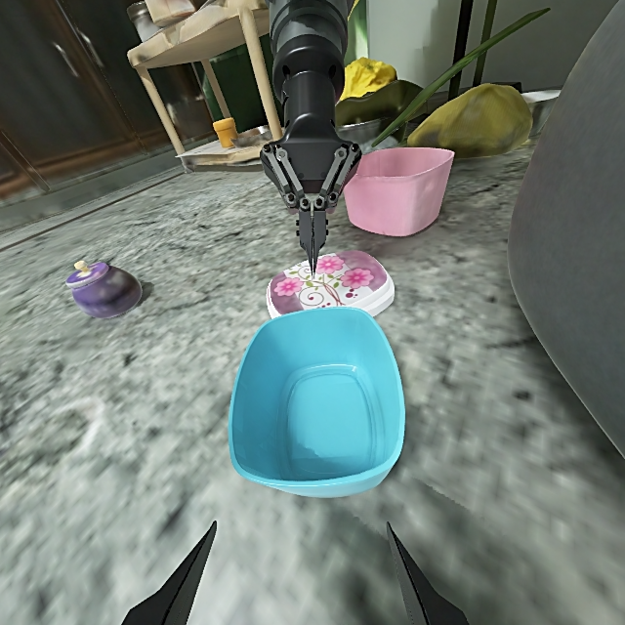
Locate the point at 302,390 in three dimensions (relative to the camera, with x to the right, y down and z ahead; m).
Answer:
(-0.010, 0.078, 0.248)

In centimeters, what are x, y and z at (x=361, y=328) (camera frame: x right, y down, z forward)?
(4.4, 1.4, 21.9)

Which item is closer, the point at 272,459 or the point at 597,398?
the point at 597,398

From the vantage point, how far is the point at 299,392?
0.247m

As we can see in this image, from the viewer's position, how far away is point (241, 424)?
0.554 ft

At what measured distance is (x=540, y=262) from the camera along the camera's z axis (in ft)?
0.538

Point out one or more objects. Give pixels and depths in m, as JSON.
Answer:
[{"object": "blue plastic container", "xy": [341, 439], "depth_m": 0.207}, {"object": "pink plastic container", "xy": [395, 193], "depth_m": 0.372}, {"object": "small purple jar", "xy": [100, 304], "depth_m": 0.391}, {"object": "beige rack", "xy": [235, 30], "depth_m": 0.818}]

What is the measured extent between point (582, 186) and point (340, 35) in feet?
0.788

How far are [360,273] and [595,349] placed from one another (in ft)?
0.752

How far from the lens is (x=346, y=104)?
0.772 m

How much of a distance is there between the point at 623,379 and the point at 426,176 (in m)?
0.330

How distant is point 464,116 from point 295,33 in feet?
1.902

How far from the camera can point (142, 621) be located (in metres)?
0.069

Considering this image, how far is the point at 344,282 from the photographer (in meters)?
0.324

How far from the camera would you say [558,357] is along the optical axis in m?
0.161

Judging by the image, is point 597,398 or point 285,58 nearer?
point 597,398

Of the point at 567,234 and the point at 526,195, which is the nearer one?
the point at 567,234

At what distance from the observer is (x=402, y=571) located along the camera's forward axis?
0.088 metres
